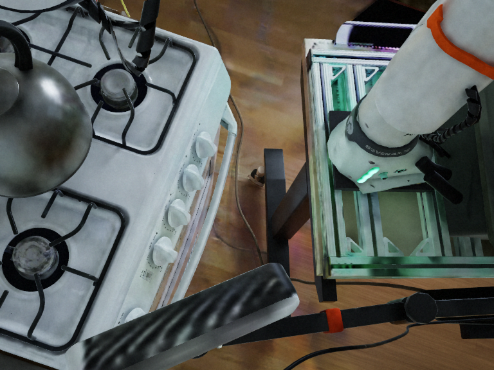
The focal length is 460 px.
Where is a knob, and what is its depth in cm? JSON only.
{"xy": [175, 210], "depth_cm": 79.8}
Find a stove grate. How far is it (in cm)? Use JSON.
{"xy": [157, 38], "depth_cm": 86.6}
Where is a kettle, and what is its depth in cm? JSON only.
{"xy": [37, 150], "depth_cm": 58.7}
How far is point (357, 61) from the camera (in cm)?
103.1
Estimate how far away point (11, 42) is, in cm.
55.7
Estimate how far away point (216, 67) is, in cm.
88.0
